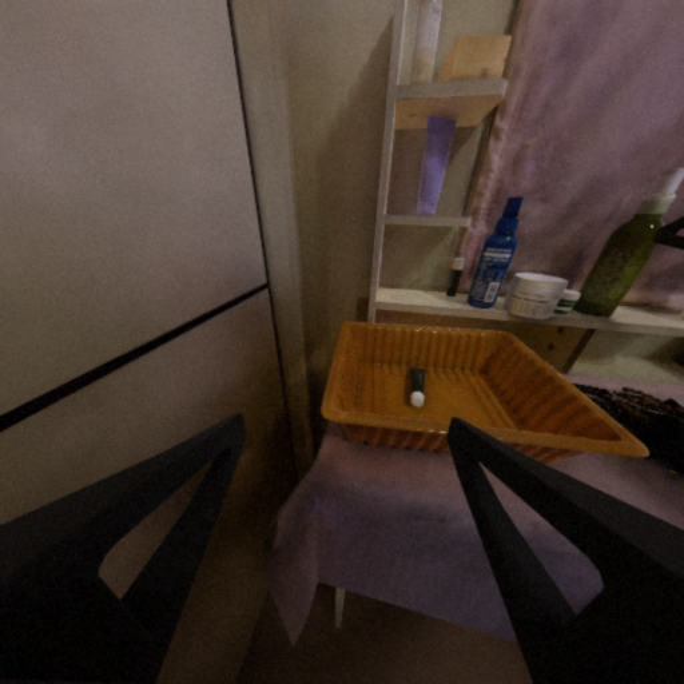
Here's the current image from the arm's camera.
Prompt: How far apart, point to point, are the white cream jar @ [535, 302] and the purple tube @ [436, 142]?
Response: Close to 254 mm.

Prompt: Let me check the distance from the orange tray @ [376, 392] to point [258, 201].
Response: About 372 mm, straight-line.

Prompt: Can you estimate how far point [190, 470] is from the tan carton @ [469, 54]?
Response: ~433 mm

Prompt: please estimate depth for the blue spray bottle @ [488, 269]
Response: Around 324 mm.

Prompt: What's the range from the camera to the purple tube @ [436, 142]?
Response: That's 289 mm.

Prompt: distance from camera to the orange tray @ [376, 392]?
Response: The depth is 311 mm.

Prompt: Does the tan carton @ [469, 54] or the green oil bottle @ [624, 253] sit farther from the camera?
Response: My answer is the green oil bottle.

Prompt: Find the depth of the white cream jar @ [535, 302].
Response: I'd estimate 307 mm.

